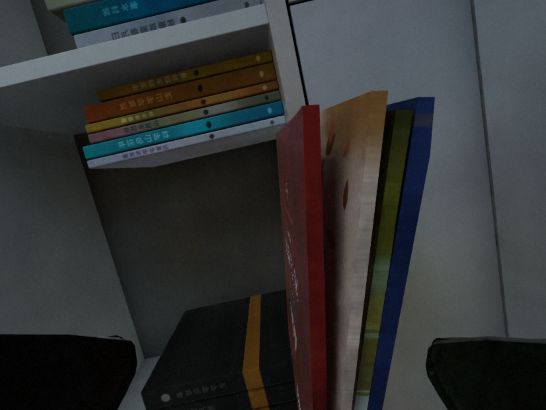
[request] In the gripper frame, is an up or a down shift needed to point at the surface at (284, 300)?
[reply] Down
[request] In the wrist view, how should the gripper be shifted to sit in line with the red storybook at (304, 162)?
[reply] Right by 0.9 cm, up by 4.8 cm
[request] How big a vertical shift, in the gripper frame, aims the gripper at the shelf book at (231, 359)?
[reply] Down by 20.4 cm
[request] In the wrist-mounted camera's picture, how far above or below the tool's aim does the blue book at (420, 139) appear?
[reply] Up by 5.6 cm
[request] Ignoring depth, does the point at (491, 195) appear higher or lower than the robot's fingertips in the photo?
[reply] Higher
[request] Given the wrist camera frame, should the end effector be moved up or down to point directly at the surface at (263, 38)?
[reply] Up
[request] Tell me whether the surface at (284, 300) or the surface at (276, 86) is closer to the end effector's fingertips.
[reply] The surface at (276, 86)
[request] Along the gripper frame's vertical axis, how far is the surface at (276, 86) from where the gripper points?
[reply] Up by 11.2 cm
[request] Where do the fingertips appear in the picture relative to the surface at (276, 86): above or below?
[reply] Below
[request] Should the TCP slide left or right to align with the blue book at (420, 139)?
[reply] Right
